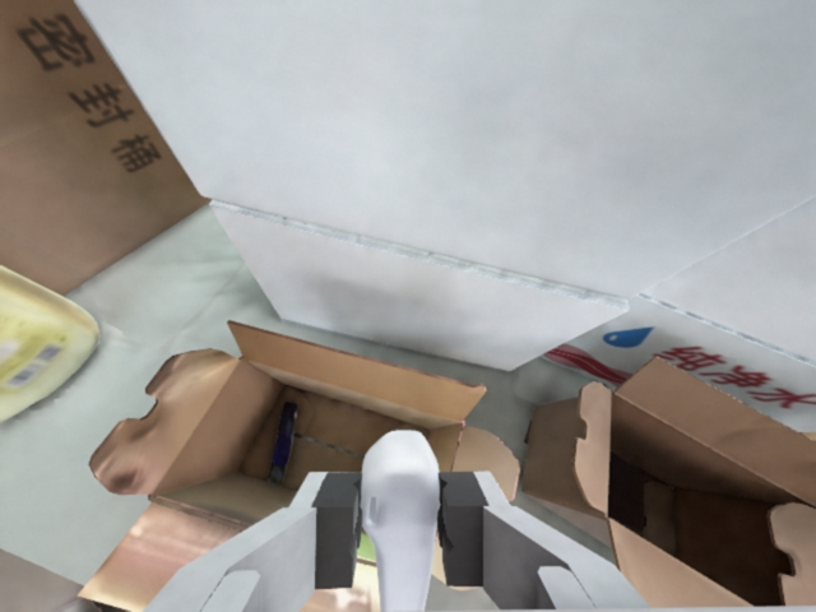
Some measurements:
left or right for the small purple cutter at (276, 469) Relative to my fingers, the small purple cutter is on my left.
Depth estimate for the small purple cutter, please. A rough figure will do. The image puts the small purple cutter at a depth of 32 cm.
